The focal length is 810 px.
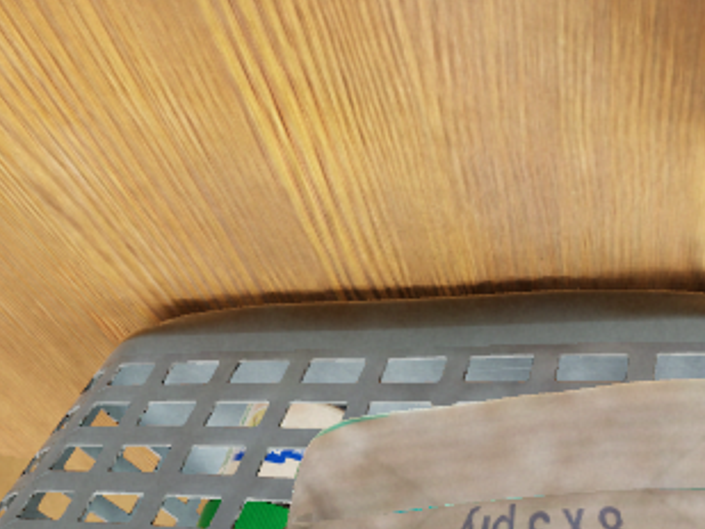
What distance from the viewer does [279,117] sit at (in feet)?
1.025

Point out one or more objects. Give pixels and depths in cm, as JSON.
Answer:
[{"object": "tissue pack", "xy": [678, 498], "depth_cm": 6.5}]

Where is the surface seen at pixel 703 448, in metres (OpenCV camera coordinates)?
(0.031, 0.016, 0.067)

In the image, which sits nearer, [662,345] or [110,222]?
[662,345]

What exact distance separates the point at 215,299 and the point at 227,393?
0.275 feet

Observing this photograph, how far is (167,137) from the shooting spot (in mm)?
340

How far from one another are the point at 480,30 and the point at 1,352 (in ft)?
1.317

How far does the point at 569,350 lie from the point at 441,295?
8.6 cm

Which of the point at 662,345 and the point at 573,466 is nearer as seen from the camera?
the point at 573,466

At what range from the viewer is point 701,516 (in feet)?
0.207

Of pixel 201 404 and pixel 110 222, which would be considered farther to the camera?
pixel 110 222

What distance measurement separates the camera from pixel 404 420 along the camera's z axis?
3.13 inches

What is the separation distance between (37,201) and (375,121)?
0.181 metres

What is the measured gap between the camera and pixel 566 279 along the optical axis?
0.333 meters

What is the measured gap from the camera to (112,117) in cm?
34.0

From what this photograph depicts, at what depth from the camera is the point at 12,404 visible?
1.990 ft

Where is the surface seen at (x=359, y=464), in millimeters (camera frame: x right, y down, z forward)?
(1, 19, 79)

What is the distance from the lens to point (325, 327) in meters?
0.360
